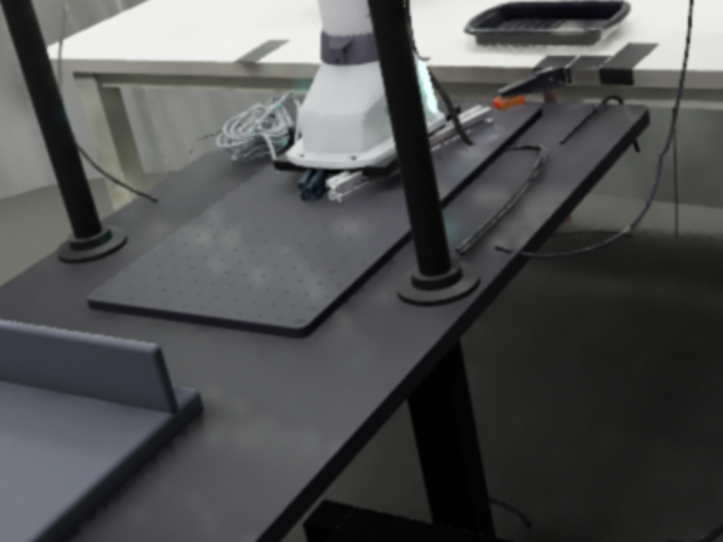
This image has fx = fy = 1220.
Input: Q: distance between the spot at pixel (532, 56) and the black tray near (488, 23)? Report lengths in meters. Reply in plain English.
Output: Roughly 0.16m.
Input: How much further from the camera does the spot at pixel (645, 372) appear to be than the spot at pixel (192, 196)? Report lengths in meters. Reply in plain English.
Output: The gap is 0.72m.
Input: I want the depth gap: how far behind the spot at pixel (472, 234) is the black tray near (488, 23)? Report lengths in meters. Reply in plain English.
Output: 0.56m more distance.
